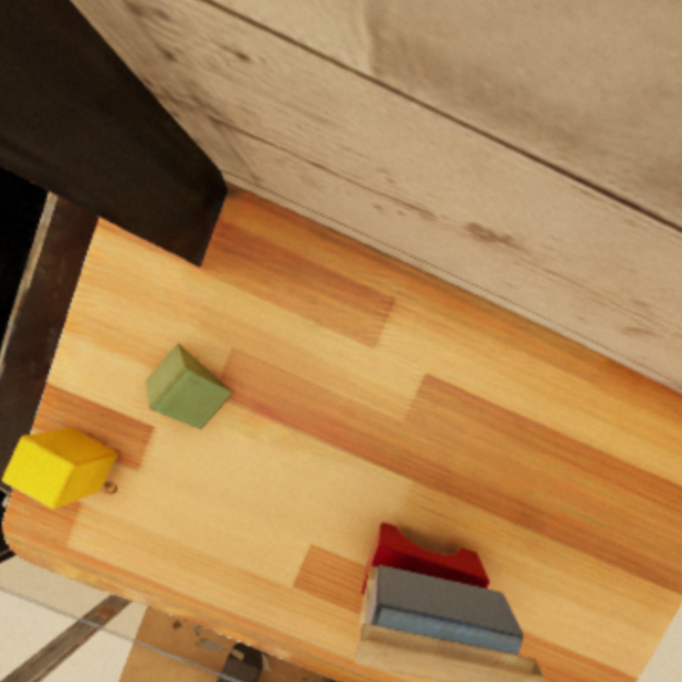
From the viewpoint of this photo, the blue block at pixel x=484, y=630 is 11.5 centimeters away.
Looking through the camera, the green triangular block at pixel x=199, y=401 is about 21.1 centimeters away.
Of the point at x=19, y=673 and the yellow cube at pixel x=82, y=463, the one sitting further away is the point at x=19, y=673.
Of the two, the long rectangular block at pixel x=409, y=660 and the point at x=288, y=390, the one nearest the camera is the long rectangular block at pixel x=409, y=660.
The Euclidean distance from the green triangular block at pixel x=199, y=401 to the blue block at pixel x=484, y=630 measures 17.6 centimeters.
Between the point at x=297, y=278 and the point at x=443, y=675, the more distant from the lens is the point at x=297, y=278.
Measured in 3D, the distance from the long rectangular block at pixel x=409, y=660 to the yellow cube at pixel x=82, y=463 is 18.4 centimeters.
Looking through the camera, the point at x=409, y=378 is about 20.3 centimeters away.
